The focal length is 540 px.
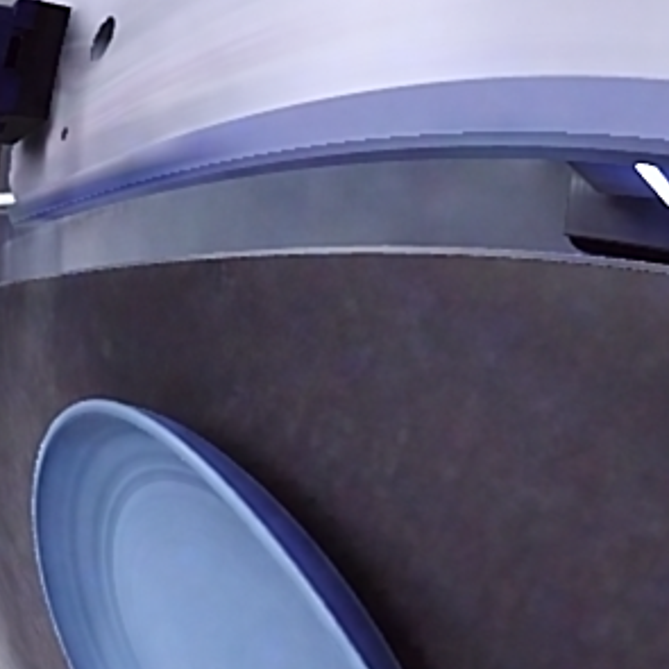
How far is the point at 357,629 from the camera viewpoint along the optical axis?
3.43 inches

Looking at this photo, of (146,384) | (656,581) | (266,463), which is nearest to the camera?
(656,581)

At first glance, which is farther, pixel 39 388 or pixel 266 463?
pixel 39 388

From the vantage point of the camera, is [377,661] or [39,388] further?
[39,388]

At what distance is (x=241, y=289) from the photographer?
136mm

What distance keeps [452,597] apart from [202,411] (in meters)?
0.09

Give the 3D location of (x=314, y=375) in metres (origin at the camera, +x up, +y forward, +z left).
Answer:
(-0.009, 0.121, 0.005)

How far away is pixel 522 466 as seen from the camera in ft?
0.30

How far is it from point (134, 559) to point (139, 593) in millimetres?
15

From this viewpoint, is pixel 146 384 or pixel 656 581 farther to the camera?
pixel 146 384

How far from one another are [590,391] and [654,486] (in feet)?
0.06

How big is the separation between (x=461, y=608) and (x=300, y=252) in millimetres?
86

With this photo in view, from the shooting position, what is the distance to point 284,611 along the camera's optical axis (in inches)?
5.04

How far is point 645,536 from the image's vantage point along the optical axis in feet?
0.25

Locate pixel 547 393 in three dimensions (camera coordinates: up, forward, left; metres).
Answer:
(-0.009, 0.088, -0.037)

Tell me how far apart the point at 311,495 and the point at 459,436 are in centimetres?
4.3

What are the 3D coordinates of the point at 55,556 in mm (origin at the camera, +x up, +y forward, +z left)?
(-84, 195, 122)

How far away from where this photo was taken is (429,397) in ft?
0.34

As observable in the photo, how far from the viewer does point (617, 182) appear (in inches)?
21.08

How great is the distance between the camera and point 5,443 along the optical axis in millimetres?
288

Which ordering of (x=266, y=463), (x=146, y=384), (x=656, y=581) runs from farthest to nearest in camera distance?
1. (x=146, y=384)
2. (x=266, y=463)
3. (x=656, y=581)

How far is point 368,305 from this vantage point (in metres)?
0.11
